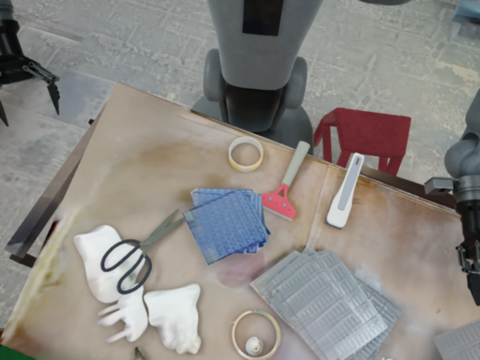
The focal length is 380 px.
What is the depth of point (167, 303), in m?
0.80
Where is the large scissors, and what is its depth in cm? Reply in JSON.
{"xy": [147, 244], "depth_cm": 84.3}
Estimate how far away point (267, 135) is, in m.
1.47
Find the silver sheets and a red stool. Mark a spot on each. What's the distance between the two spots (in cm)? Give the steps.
Silver sheets: pixel (342, 317), depth ≈ 77.9 cm
Red stool: pixel (375, 135), depth ≈ 136.4 cm
Offset across the image ≈ 52.4 cm
Depth offset = 136.4 - 77.9 = 58.5 cm
Total distance = sqrt(offset across the image^2 + depth offset^2) = sqrt(52.4^2 + 58.5^2) = 78.5 cm
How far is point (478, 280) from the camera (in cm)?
75.1
